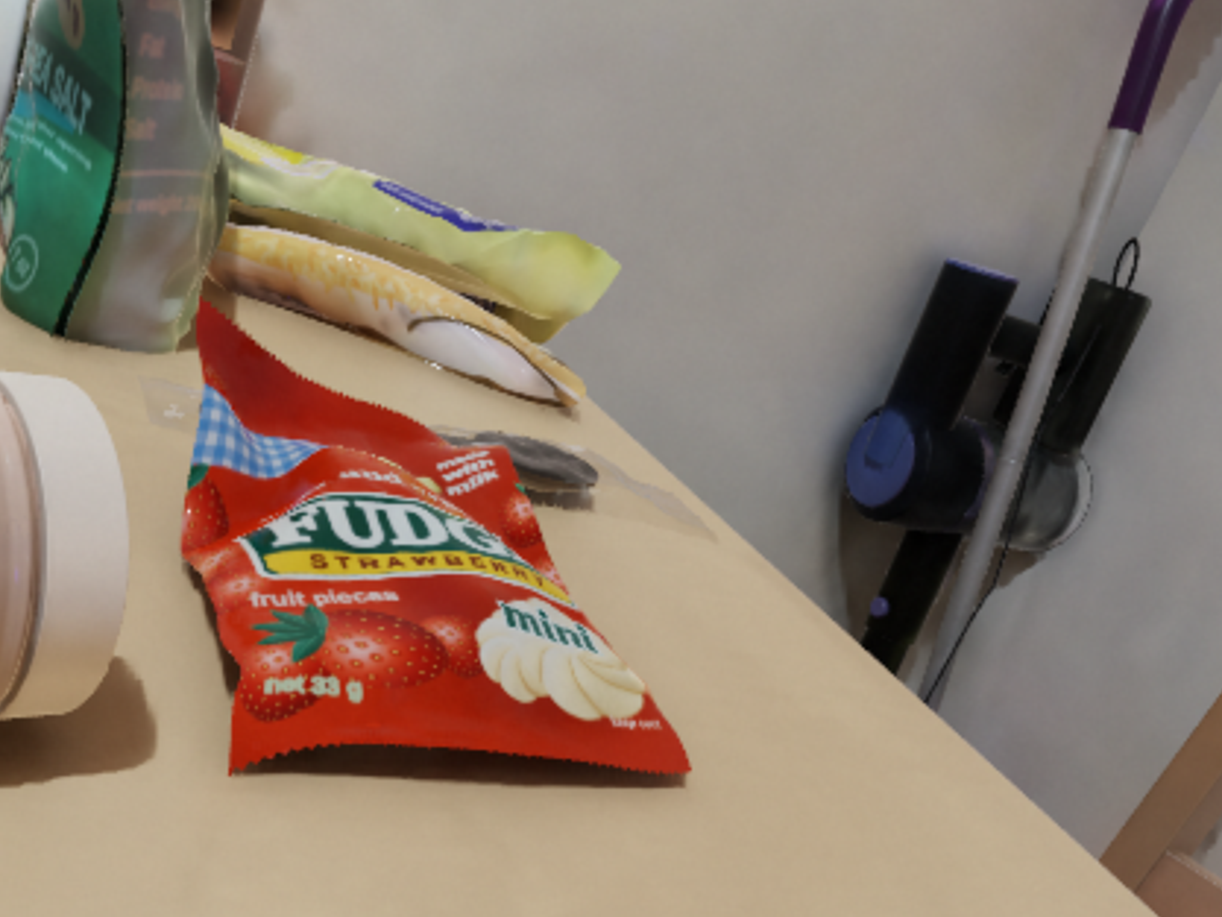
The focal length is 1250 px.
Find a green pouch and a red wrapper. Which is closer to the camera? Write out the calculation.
Green pouch: at (101, 60), depth ≈ 34.9 cm
Red wrapper: at (356, 514), depth ≈ 27.5 cm
Depths: 27.5 < 34.9
Closer to the camera: red wrapper
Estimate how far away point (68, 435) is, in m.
0.18
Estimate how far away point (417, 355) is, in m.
0.51
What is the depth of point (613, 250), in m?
0.93
